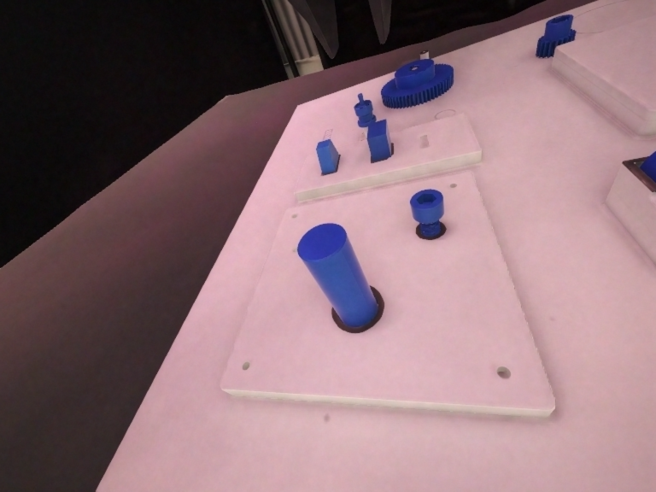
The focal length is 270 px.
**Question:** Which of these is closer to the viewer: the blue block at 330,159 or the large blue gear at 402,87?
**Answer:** Looking at the blue block at 330,159 and the large blue gear at 402,87, the camera sits closer to the blue block.

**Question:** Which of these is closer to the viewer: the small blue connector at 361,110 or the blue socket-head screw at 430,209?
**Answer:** Looking at the small blue connector at 361,110 and the blue socket-head screw at 430,209, the camera sits closer to the blue socket-head screw.

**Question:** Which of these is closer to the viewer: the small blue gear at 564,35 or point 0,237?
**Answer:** Looking at the small blue gear at 564,35 and point 0,237, the camera sits closer to the small blue gear at 564,35.

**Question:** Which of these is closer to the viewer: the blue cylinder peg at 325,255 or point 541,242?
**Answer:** Looking at the blue cylinder peg at 325,255 and point 541,242, the camera sits closer to the blue cylinder peg at 325,255.

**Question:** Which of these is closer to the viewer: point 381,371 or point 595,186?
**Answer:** Looking at point 381,371 and point 595,186, the camera sits closer to point 381,371.

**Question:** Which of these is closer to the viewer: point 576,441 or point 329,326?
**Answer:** Looking at point 576,441 and point 329,326, the camera sits closer to point 576,441.

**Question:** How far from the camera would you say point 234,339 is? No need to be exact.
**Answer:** Looking through the camera, point 234,339 is about 13 centimetres away.

